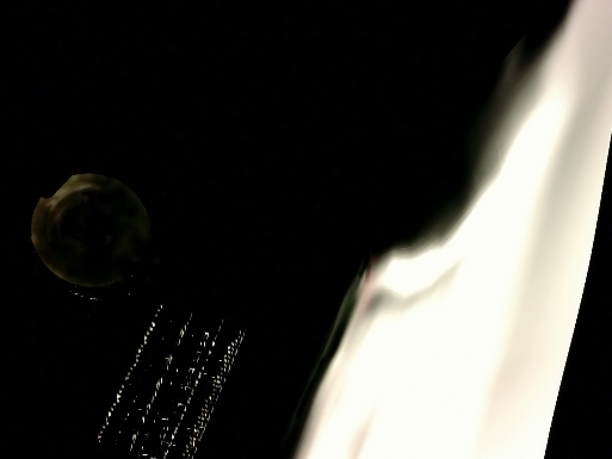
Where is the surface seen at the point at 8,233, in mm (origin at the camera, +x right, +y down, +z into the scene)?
(-451, 6, 1093)

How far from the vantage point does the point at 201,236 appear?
1.169 meters

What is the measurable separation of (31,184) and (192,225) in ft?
0.962

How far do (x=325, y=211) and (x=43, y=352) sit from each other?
506 mm

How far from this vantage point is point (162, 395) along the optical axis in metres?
1.080

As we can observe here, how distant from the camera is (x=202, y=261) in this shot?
115.7 centimetres

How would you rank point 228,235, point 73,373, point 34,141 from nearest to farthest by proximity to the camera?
point 34,141 → point 73,373 → point 228,235

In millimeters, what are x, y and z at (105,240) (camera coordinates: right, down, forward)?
(-310, 17, 1107)

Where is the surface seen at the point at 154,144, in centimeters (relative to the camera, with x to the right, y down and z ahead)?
(-25.3, -14.2, 119.5)

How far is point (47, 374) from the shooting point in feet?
3.438

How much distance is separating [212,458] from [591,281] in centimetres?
61.6

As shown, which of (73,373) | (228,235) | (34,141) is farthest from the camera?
(228,235)

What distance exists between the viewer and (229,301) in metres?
1.150

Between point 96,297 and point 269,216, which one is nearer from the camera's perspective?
point 96,297

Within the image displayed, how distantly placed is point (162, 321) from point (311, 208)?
32.1 cm

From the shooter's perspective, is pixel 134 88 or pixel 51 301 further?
pixel 134 88

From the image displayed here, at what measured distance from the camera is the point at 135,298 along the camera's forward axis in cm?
111.3

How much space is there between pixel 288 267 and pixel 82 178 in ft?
1.165

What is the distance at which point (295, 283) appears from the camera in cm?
118.7

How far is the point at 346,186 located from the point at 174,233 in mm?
316

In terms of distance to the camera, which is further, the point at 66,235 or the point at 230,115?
the point at 230,115

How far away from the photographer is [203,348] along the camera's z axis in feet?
3.569

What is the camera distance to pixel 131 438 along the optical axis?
105.2cm
